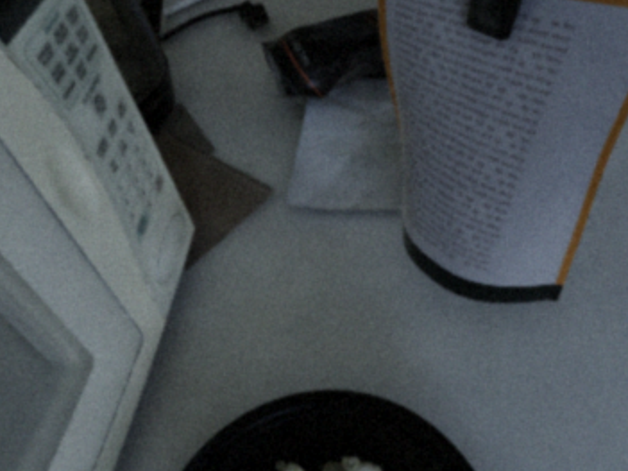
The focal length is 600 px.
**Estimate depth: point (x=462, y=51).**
around 30.4 cm

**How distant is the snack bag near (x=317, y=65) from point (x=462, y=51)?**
around 25.8 cm

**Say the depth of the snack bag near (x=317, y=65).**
around 54.4 cm

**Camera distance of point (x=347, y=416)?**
around 33.4 cm

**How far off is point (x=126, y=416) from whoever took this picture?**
around 38.4 cm

